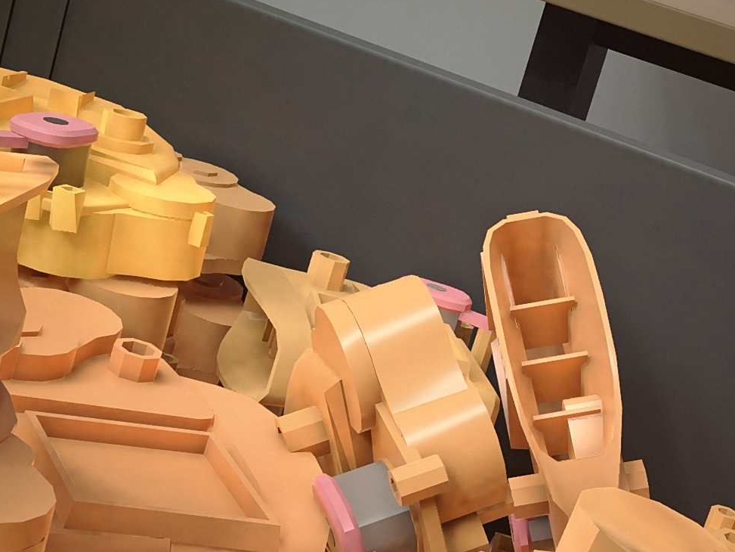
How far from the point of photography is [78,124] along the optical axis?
0.417 metres

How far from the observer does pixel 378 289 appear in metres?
0.343

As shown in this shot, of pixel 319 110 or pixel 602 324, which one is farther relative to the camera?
pixel 319 110

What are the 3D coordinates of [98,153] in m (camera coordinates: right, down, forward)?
(-0.068, -0.031, 0.434)

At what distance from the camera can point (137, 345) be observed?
0.379m

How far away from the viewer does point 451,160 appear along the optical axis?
528 mm

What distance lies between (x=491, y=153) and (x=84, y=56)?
150mm

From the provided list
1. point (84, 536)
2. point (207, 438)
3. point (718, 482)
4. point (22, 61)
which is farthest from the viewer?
point (22, 61)

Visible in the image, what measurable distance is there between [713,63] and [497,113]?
126.6cm

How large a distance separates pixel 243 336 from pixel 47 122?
10.3cm

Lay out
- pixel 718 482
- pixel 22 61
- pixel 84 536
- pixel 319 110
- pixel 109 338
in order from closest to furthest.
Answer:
pixel 84 536
pixel 109 338
pixel 718 482
pixel 319 110
pixel 22 61

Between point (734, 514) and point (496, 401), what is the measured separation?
0.067 metres

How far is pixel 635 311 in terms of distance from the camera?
0.508 meters

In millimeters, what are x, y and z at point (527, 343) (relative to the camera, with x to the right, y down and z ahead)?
(43, 18, 462)

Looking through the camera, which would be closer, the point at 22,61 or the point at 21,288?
the point at 21,288

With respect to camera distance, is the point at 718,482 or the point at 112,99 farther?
the point at 112,99

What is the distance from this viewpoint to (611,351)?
1.388ft

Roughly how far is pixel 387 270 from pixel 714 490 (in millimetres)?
121

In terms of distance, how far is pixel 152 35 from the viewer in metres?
0.569

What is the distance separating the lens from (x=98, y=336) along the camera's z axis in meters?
0.378

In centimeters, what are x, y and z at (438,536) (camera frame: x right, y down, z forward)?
(1.3, 4.9, 32.6)

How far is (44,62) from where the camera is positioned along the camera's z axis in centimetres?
58.9

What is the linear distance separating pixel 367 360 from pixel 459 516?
3.6cm
